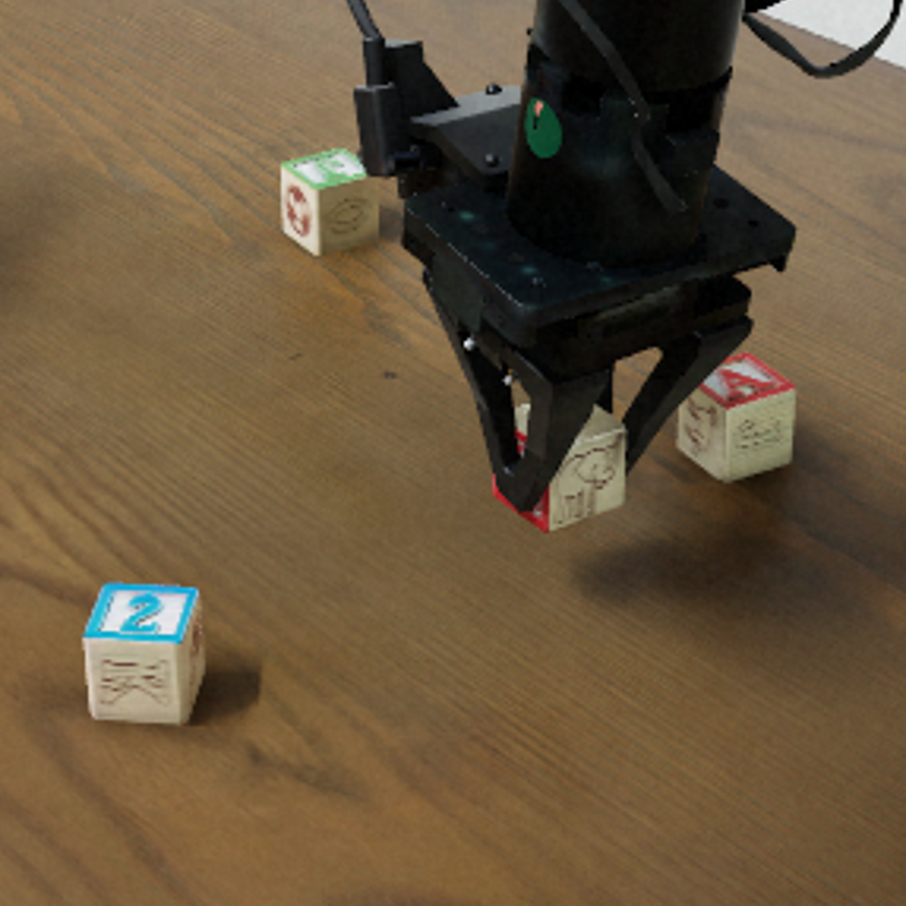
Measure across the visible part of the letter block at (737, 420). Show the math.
Real size ≈ 4.4 cm
Opposite edges: (737, 357), (737, 479)
Size in the image = 479 − 357 = 122 px
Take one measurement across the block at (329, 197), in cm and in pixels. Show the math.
Real size ≈ 4.2 cm
Opposite edges: (329, 151), (329, 251)
Size in the image = 251 − 151 = 100 px
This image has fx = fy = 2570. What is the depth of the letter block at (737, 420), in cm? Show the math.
Depth = focal length × real size ÷ size in the image = 2570 × 4.4 ÷ 122 = 92.7 cm
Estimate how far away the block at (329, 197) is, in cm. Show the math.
Depth = focal length × real size ÷ size in the image = 2570 × 4.2 ÷ 100 = 107.9 cm
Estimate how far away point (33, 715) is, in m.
0.776
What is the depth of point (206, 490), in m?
0.885
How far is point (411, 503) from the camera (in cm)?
87.7
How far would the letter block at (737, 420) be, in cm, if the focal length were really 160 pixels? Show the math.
Depth = focal length × real size ÷ size in the image = 160 × 4.4 ÷ 122 = 5.8 cm
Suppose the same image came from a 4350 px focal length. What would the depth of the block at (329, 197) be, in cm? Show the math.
Depth = focal length × real size ÷ size in the image = 4350 × 4.2 ÷ 100 = 182.7 cm
